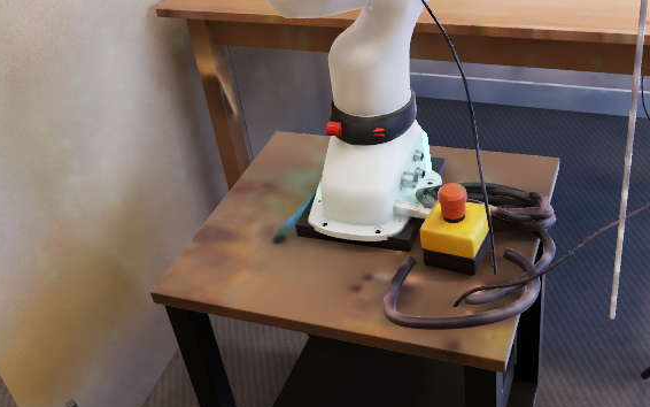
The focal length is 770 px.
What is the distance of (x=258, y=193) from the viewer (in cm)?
123.1

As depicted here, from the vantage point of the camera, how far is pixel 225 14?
4.716ft

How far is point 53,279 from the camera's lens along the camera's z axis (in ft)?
4.347

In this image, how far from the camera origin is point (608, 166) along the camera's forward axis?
2.136 metres

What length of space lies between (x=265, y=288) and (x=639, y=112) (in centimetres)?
165.0

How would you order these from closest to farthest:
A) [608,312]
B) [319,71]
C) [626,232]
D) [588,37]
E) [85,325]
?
[588,37] < [85,325] < [608,312] < [626,232] < [319,71]

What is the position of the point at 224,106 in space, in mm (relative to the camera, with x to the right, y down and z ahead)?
(-209, -202, 1611)

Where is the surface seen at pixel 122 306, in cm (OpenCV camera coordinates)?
(-40.1, 20.3, 152.7)

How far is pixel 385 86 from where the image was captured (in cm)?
104.6

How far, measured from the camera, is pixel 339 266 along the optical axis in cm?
106.5

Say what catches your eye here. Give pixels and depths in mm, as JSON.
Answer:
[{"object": "emergency stop box", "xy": [461, 230], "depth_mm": 987}]

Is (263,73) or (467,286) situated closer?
(467,286)

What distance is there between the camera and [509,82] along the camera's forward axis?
94.99 inches

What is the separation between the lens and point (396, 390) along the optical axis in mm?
1370

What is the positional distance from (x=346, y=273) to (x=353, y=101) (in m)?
0.234

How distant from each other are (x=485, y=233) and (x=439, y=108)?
5.041ft

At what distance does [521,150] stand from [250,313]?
1439 mm

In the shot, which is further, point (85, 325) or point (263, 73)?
point (263, 73)
